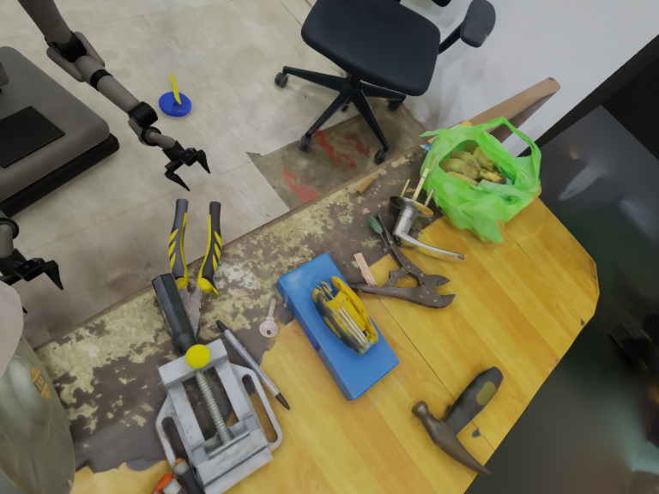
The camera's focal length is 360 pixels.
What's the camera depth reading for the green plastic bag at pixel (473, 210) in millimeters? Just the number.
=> 553
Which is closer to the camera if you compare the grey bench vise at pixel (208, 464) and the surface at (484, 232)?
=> grey bench vise at pixel (208, 464)
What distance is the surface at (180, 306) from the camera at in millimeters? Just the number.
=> 400
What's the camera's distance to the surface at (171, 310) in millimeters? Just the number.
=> 393
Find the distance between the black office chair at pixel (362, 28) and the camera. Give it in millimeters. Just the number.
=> 1318
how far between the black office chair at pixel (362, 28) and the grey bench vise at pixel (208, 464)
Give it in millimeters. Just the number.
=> 1413
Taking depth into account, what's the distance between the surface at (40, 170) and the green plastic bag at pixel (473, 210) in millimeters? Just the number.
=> 1275
